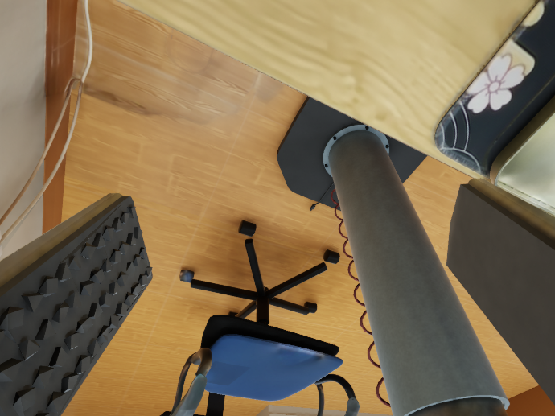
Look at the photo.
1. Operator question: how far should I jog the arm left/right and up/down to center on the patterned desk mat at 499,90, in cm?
Right by 14.1 cm, up by 2.6 cm.
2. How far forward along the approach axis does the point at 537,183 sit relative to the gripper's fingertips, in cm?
Roughly 19.6 cm.
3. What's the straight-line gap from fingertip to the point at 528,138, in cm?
Roughly 23.6 cm.
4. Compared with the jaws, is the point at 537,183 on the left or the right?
Right.
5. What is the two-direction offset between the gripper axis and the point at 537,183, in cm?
Right by 21.1 cm, down by 5.1 cm.
